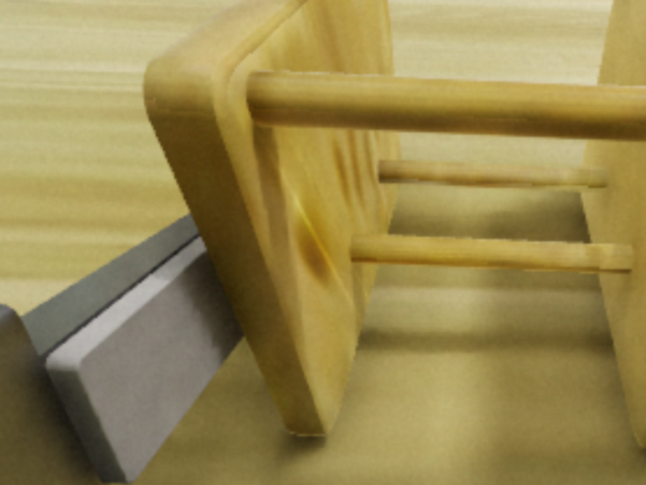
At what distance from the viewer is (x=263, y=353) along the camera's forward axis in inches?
3.31

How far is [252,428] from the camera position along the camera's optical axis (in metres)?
0.107

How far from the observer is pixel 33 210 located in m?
0.187

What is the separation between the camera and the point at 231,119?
0.061 m

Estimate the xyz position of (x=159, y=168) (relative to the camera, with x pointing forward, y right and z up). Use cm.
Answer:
(19.9, -5.0, 2.4)

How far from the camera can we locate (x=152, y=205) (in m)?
0.180

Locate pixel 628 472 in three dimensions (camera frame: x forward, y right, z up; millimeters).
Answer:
(80, 57, -44)

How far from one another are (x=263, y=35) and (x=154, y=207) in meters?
0.119

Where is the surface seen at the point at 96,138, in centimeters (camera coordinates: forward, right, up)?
(22.3, -7.6, 3.7)

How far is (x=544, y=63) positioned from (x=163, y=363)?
9.69 inches

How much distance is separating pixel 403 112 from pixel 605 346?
0.268 feet

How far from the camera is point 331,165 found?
0.311 ft

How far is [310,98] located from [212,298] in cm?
3.2

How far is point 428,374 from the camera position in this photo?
0.108m

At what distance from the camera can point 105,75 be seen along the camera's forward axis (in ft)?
0.902

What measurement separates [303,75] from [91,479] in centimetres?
5.0

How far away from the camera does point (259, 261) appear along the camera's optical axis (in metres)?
0.071

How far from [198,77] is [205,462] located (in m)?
0.075
